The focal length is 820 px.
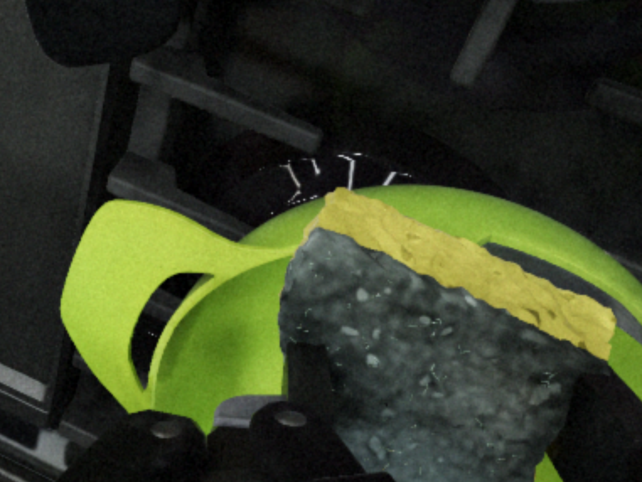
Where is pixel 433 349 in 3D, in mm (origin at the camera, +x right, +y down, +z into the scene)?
(20, 20, 155)

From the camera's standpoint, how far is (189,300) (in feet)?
0.86

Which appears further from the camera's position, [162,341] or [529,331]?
[162,341]

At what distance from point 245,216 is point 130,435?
12.17 inches

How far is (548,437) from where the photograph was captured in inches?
6.34

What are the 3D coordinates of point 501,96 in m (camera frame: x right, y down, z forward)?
(0.076, -0.061, 0.370)

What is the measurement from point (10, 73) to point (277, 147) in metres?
0.13

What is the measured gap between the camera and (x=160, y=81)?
0.32m

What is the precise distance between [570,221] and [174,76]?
0.19m

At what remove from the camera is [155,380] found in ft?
0.94

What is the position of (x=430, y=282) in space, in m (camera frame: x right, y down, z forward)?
(0.019, 0.008, 0.153)

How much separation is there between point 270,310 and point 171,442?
0.23 meters

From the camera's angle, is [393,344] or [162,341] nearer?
[393,344]

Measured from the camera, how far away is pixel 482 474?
0.541ft

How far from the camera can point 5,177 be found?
0.38m

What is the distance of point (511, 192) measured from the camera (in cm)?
39.2

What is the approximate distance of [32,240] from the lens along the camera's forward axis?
1.283ft

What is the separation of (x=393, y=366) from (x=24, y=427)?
377 mm

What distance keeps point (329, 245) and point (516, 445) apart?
55 millimetres

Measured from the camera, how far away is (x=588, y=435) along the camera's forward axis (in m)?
0.15
